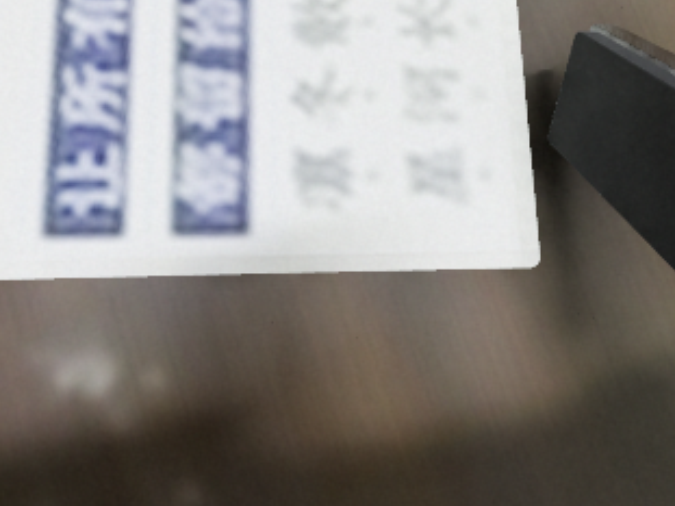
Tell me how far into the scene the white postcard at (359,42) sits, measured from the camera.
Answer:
9.4 centimeters
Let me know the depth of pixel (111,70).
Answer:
8.9 centimeters
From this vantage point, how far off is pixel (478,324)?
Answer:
10.2 centimeters
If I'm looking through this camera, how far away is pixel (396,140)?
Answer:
9.6 centimeters
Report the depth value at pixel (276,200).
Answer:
9.4 centimeters
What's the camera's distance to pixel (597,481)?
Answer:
10.6 centimeters
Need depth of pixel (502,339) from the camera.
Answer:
10.3 centimeters
